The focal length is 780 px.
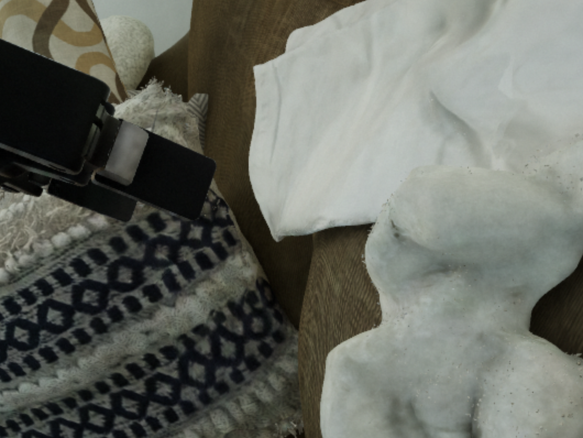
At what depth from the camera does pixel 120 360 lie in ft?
2.73

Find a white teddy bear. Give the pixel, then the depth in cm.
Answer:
[471, 234], 32.3 cm

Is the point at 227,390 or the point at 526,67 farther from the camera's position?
the point at 227,390

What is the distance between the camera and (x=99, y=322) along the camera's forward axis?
2.661 ft

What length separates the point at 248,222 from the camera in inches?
35.17

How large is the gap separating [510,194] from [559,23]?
157mm

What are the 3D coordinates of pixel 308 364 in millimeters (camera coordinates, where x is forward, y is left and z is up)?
(624, -14, -117)

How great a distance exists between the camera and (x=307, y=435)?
66.6 centimetres

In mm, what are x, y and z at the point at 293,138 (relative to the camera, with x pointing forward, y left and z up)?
(638, -1, 66)

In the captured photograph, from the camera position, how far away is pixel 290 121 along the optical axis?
2.110ft

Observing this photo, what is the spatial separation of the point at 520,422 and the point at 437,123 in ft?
0.70

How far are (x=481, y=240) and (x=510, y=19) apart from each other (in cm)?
19.9

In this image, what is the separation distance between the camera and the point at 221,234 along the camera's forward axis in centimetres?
84.0

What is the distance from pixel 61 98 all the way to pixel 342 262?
33.0 cm

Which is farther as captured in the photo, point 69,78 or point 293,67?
point 293,67

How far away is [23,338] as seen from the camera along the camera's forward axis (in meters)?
0.81

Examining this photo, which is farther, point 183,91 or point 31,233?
point 183,91

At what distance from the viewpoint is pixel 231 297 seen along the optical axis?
0.84 m
